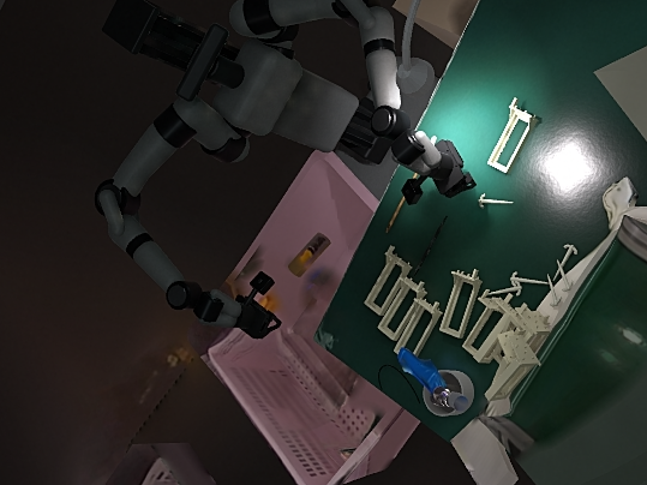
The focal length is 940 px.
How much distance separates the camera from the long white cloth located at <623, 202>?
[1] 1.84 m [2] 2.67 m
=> [1]
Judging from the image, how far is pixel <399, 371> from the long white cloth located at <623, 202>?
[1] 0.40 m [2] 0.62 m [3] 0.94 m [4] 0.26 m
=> [2]
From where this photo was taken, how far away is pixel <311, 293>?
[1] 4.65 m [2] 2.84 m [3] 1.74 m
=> [2]
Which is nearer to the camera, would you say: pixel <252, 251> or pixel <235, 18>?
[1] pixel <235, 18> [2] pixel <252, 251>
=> [1]
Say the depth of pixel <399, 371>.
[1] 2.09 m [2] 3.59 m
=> [1]
